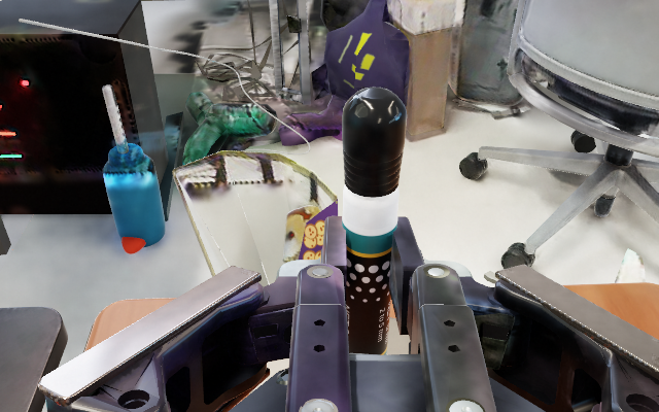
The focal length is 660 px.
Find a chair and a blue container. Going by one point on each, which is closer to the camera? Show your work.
Chair: at (613, 80), depth: about 125.9 cm
Blue container: at (132, 215), depth: about 158.8 cm
Depths: 125.9 < 158.8
Closer: chair
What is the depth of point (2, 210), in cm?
176.1
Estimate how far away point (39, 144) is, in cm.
163.9
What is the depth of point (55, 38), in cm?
147.4
